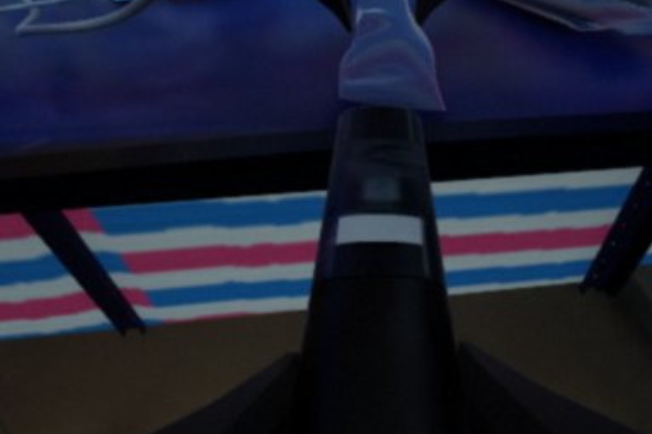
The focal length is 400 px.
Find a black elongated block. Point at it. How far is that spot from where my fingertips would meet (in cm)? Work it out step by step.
Where the fingertips would meet: pixel (379, 369), depth ≈ 10.2 cm
Black elongated block: pixel (382, 354), depth ≈ 9.1 cm
Ahead = object depth − fingertip depth = 9.1 − 10.2 = -1.1 cm
Right of the fingertips ≈ 0.1 cm
Down from the fingertips ≈ -0.7 cm
Straight-line distance = √(ahead² + right² + down²) = √((-1.1)² + 0.1² + (-0.7)²) = 1.3 cm
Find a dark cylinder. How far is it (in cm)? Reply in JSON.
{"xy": [373, 206], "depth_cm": 13.2}
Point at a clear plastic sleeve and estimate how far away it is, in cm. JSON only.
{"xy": [378, 45], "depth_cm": 23.9}
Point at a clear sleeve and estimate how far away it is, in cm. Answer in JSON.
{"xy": [625, 14], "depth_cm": 29.1}
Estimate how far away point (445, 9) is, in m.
0.370
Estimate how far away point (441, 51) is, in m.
0.291
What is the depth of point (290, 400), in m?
0.090
